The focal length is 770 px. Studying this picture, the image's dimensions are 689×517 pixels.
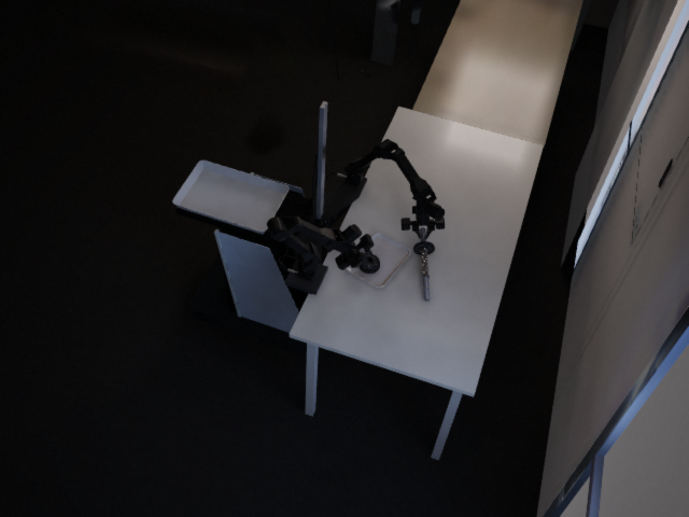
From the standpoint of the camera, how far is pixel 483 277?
3.342 m

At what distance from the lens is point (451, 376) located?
3030 mm

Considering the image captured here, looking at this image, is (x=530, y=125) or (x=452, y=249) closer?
(x=452, y=249)

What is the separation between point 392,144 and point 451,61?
3.976ft

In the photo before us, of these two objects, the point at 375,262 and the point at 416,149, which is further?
the point at 416,149

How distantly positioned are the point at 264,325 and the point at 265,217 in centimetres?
66.4

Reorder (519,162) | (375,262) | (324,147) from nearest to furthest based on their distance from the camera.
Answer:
(324,147), (375,262), (519,162)

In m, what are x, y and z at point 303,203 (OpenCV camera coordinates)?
(-0.191, -0.255, 3.556)

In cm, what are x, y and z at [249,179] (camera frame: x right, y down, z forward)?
(-44.5, -36.9, 360.3)

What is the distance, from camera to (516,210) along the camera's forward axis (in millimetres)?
3594

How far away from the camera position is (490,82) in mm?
4164

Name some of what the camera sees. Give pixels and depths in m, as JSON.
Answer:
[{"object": "white tray", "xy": [391, 256], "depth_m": 3.380}]

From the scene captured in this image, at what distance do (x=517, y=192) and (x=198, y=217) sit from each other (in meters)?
1.495

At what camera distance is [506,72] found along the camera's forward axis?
4.223 m

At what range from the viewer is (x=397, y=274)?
10.920 ft

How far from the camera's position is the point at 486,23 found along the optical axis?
4.497 meters

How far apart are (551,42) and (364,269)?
6.623 ft

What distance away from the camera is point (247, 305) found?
3815mm
